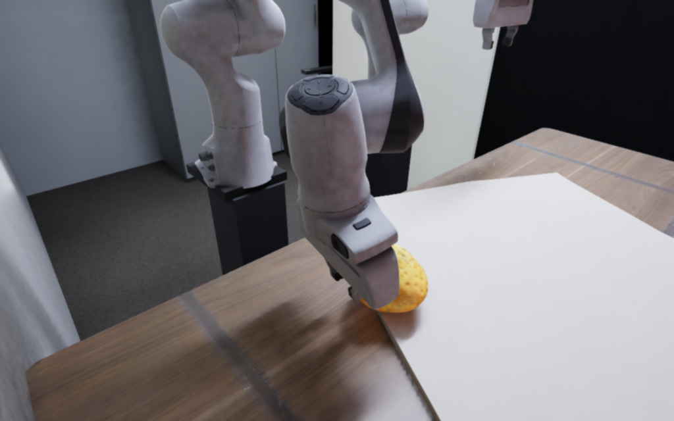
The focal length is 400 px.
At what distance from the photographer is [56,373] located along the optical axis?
52.5 centimetres

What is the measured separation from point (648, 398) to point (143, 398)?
615mm

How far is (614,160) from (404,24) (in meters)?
0.700

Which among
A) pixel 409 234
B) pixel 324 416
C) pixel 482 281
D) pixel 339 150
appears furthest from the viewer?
pixel 409 234

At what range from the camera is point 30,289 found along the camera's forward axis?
2.999ft

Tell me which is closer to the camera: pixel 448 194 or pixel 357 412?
pixel 357 412

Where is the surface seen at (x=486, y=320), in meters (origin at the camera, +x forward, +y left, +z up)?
(0.594, -0.220, -0.163)

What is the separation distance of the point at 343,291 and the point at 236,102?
46.2 centimetres

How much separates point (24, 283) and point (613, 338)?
109.8cm

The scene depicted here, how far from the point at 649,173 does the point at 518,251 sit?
0.611 meters

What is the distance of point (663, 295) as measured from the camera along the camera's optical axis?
0.645 m

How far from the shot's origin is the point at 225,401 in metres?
0.493

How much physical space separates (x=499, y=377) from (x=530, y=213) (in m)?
0.447

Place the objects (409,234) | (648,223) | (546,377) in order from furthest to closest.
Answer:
(648,223) → (409,234) → (546,377)

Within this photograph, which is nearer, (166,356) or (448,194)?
(166,356)

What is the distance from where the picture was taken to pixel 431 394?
1.607 feet

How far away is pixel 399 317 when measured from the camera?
0.599m

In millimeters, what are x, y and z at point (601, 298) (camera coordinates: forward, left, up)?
(636, -418, -140)

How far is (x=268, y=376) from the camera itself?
0.524m

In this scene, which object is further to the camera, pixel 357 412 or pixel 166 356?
pixel 166 356

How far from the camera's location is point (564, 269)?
2.288 feet

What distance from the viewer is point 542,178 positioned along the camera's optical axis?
3.261 feet

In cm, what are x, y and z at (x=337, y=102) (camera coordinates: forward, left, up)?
(40.0, 0.0, 10.8)
